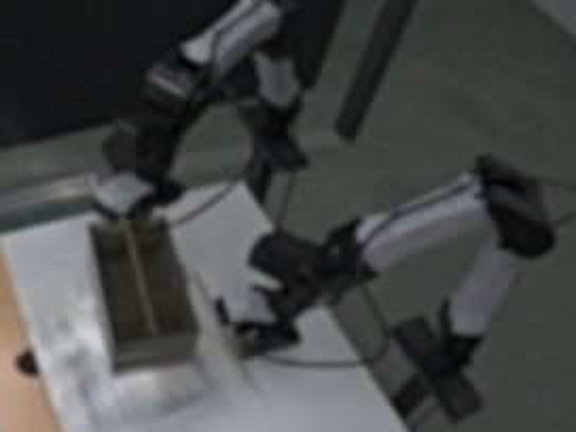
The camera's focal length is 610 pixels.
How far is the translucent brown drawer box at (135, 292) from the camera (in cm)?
92.4
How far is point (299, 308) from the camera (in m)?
0.893
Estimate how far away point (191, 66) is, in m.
0.791
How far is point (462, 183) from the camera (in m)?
0.737
